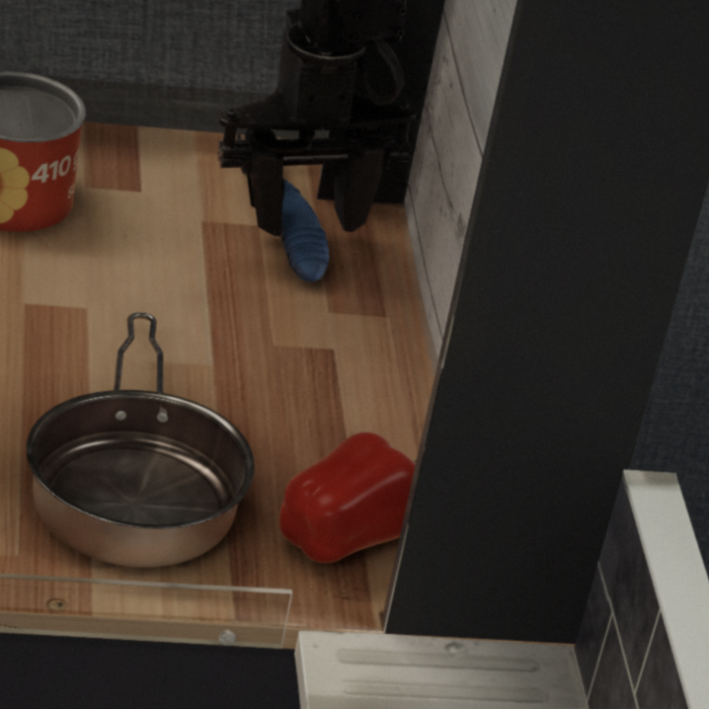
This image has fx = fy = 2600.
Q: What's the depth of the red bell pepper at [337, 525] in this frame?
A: approximately 112.0 centimeters
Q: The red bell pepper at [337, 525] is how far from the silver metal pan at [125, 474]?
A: approximately 11.0 centimeters
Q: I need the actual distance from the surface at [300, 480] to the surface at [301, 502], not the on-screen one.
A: approximately 1.0 centimeters
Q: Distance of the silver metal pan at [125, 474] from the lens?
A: approximately 117.1 centimeters
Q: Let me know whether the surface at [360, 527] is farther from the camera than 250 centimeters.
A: nope
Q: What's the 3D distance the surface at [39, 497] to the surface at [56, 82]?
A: approximately 28.8 centimeters
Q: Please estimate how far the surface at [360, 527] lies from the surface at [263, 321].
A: approximately 18.7 centimeters
